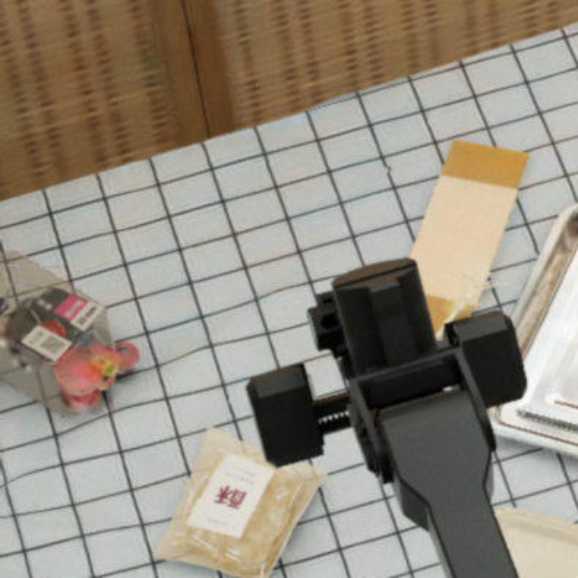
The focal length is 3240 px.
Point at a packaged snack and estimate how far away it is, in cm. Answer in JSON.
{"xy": [221, 509], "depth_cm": 253.3}
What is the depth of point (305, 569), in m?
2.54
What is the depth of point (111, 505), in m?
2.58
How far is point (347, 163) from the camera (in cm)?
278.7
